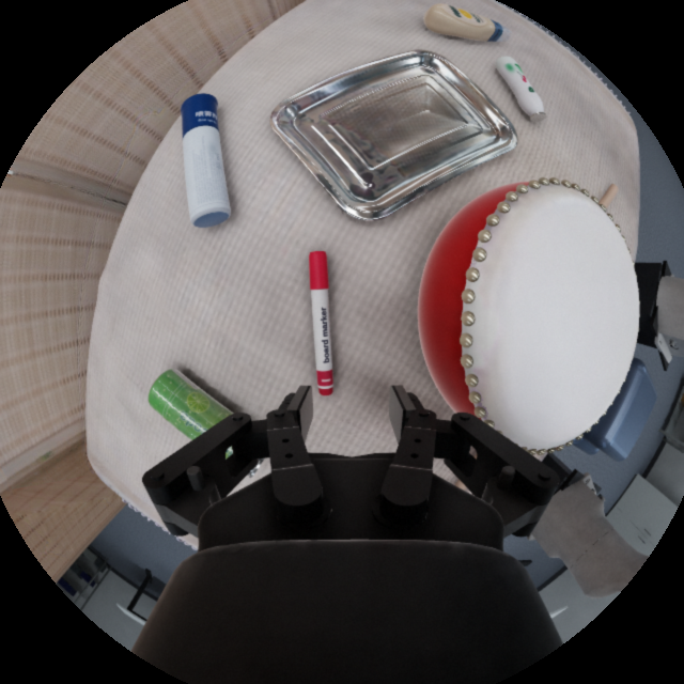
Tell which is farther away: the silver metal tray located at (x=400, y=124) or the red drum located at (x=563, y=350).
silver metal tray

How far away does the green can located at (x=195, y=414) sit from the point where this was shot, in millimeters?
231

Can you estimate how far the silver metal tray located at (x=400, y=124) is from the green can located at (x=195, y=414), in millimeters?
386

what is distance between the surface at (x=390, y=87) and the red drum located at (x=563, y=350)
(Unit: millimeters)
332

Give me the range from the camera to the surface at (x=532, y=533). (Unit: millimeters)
320

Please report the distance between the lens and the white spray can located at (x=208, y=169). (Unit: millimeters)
192

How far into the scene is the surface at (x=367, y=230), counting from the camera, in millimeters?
241

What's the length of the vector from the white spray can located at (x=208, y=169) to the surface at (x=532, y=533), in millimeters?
779

